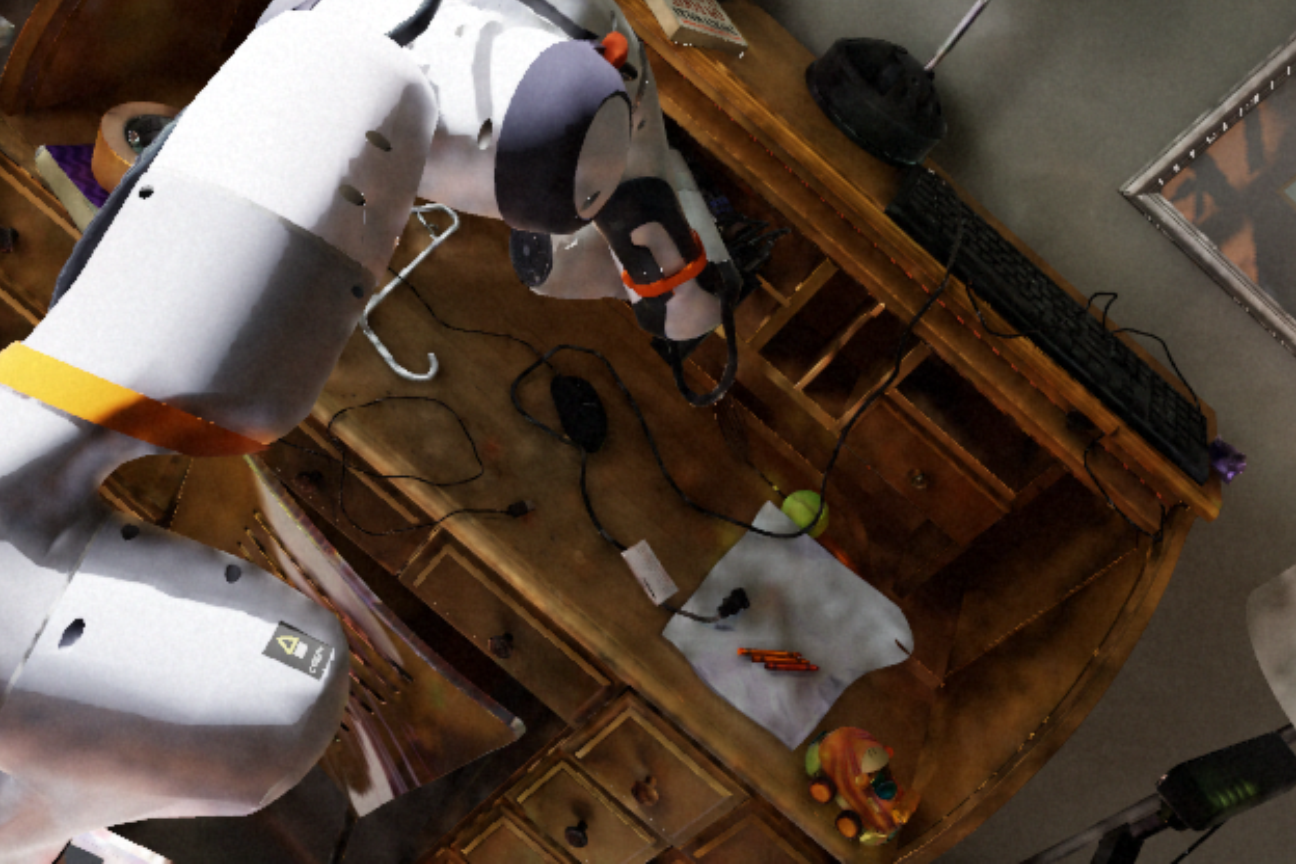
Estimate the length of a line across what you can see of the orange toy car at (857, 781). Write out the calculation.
Real size ≈ 12.6 cm
Edge pixels: (820, 733), (897, 832)
Size in pixels = √((897 − 820)² + (832 − 733)²) = 125 px
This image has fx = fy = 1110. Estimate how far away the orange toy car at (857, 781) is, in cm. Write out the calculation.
Distance from the camera = focal length × real size / size in pixels = 1110 × 12.6 / 125 = 111.9 cm
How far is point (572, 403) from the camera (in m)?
1.30
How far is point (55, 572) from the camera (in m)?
0.44
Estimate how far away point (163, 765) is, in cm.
44.8
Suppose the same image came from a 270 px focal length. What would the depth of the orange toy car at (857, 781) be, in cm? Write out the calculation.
Distance from the camera = focal length × real size / size in pixels = 270 × 12.6 / 125 = 27.2 cm
